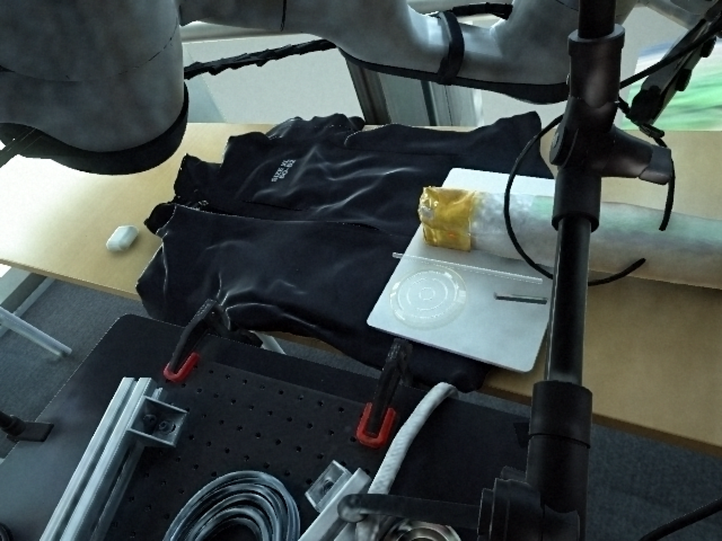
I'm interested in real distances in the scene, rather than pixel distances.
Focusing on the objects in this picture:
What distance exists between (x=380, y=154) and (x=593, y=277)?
15.29 inches

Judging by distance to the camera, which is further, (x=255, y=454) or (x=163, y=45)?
(x=255, y=454)

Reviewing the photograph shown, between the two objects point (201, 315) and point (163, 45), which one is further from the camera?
point (201, 315)

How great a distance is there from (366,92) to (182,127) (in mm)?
661

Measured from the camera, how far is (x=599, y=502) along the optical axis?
106.0 centimetres

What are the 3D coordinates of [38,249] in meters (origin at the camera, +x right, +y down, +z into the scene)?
(-0.641, -0.042, 1.005)

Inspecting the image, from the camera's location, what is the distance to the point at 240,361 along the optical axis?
2.015 feet

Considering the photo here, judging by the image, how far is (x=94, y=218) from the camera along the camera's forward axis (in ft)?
3.353

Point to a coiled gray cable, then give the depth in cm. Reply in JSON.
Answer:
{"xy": [283, 529], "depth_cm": 44.4}

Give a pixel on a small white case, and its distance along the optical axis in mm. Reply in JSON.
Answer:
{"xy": [122, 240], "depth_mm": 903}

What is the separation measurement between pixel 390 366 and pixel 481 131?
45.6cm

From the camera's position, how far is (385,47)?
1.335ft

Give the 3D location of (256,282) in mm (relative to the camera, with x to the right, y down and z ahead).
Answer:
(-147, 17, 713)

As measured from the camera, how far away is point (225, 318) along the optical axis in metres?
0.708

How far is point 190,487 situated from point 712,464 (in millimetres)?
1063

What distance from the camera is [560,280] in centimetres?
26.2

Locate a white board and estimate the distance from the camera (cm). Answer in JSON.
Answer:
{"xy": [491, 330], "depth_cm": 56.9}

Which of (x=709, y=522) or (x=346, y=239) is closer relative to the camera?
(x=346, y=239)

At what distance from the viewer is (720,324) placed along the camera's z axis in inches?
20.55

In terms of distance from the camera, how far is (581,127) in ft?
0.920
